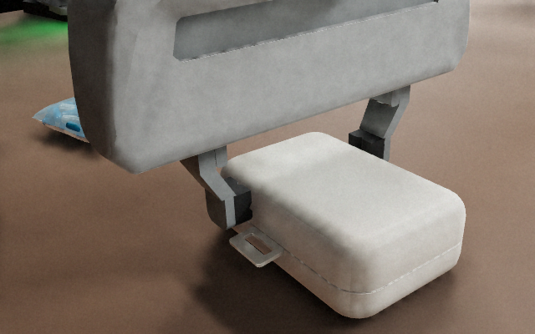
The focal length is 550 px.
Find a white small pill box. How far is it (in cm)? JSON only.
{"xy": [394, 241], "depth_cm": 21.2}
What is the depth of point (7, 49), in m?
0.671
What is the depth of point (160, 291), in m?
0.247
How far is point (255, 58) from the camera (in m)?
0.213
